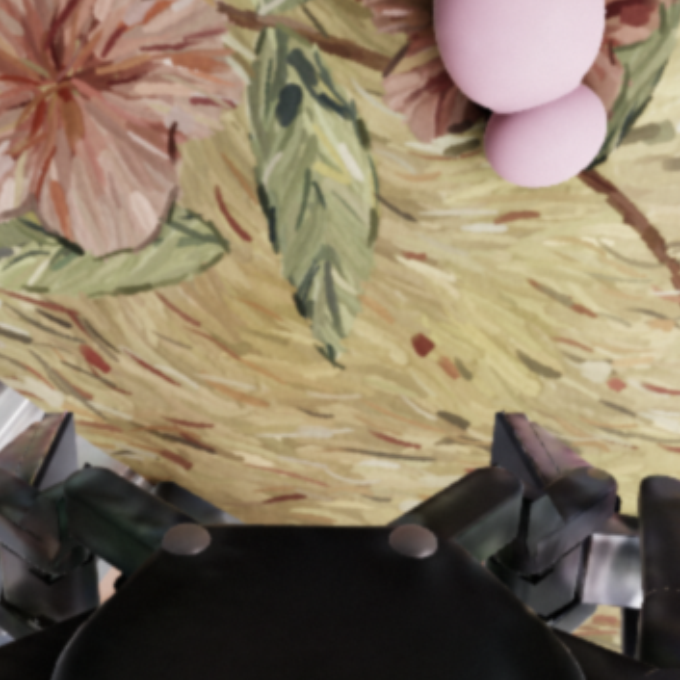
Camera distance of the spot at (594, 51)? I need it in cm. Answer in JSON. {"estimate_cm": 32.1}
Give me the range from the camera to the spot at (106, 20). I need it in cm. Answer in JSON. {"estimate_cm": 32.7}
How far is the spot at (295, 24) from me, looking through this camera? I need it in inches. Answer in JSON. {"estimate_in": 13.1}
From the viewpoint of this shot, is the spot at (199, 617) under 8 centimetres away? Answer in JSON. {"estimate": false}
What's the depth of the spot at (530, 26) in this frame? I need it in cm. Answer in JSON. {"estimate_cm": 30.4}
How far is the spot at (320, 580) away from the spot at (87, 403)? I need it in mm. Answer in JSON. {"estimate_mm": 298}
